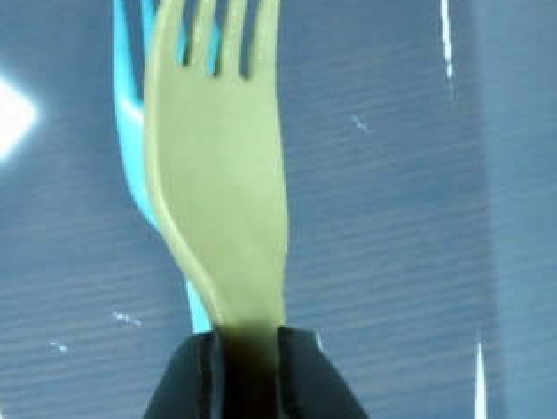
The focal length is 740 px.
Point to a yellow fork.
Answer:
[201, 121]

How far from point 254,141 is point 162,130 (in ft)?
0.060

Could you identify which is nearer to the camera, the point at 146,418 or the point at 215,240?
the point at 146,418

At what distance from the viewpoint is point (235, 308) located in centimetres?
9.6

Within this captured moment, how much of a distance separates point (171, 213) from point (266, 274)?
0.017m

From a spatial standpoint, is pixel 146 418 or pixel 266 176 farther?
pixel 266 176

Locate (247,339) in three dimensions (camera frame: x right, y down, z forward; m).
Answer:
(-0.004, 0.017, 0.096)

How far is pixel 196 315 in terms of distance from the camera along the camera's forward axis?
16.0cm

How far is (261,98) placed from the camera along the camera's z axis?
0.111 m

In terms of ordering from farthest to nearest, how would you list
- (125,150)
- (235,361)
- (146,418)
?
1. (125,150)
2. (235,361)
3. (146,418)

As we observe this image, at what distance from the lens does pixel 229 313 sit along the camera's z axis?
95mm

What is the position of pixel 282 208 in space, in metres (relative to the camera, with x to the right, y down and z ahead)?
(0.001, 0.000, 0.111)

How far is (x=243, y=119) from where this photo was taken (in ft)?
0.357

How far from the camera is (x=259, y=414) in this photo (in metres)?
0.095

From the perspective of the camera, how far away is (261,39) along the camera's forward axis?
0.110 metres

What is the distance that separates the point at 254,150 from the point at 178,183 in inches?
0.65

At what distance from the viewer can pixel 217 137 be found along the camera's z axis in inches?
4.13
